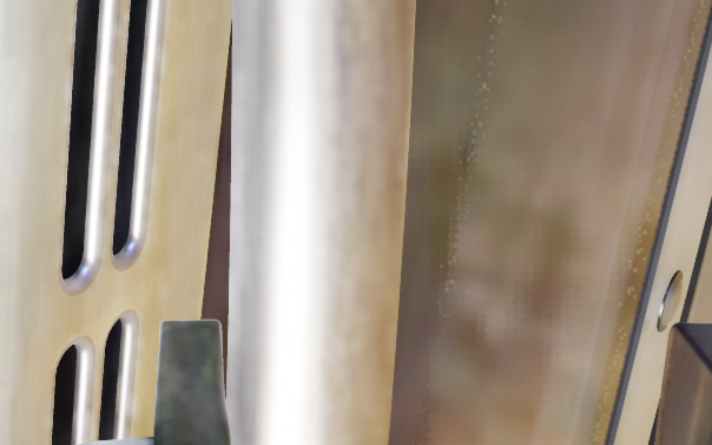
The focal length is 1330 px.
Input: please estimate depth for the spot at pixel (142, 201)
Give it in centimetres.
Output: 24.8 cm.
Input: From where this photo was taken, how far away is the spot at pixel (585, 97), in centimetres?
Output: 50.3 cm.
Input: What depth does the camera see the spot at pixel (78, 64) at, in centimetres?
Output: 23.0 cm.
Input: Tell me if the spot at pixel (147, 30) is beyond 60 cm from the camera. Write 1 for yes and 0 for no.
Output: 0
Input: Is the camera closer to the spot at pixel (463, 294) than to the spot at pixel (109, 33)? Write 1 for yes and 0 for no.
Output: 0
